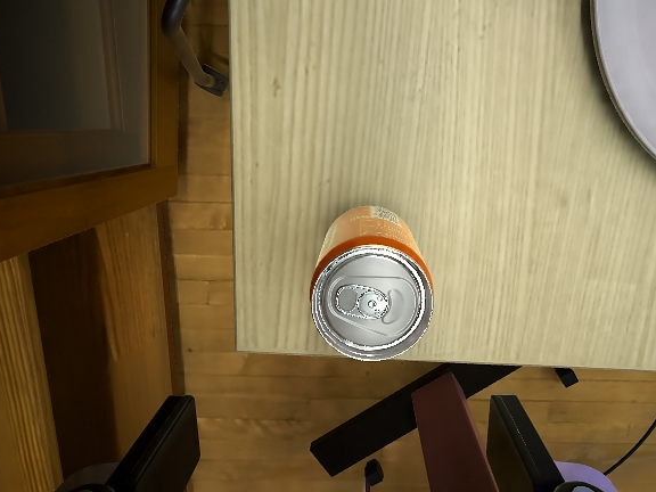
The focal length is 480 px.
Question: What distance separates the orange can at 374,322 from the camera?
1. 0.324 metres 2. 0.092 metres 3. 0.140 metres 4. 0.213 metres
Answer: 4

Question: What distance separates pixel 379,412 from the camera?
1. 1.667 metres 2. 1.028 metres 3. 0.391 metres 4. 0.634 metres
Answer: 2

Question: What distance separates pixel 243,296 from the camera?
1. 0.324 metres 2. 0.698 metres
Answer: 1

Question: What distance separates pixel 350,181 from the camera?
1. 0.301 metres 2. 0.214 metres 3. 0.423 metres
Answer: 1

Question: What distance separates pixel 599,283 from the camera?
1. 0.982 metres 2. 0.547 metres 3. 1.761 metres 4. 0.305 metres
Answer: 4

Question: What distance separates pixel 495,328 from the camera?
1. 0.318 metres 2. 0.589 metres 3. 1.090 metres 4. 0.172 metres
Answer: 1

